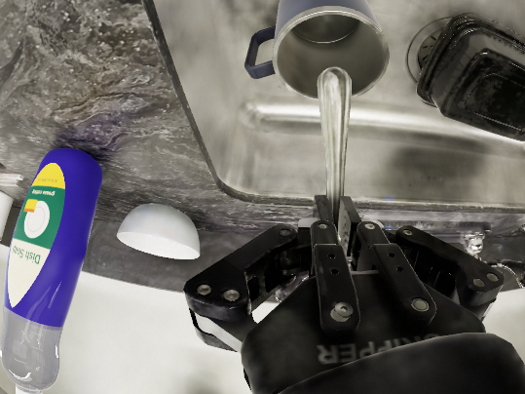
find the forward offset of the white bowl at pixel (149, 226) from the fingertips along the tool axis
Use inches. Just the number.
3.5

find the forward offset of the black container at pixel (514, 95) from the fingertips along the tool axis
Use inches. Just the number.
4.1

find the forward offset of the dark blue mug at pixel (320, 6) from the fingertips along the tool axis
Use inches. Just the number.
1.3

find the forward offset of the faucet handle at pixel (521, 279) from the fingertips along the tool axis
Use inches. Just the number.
2.5

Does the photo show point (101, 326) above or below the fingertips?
below

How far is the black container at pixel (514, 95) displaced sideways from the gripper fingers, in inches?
9.8 right

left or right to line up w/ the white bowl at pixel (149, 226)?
left

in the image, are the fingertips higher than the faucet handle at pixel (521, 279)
yes

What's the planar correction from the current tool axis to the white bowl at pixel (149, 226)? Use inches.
7.4 left / 2.6 down

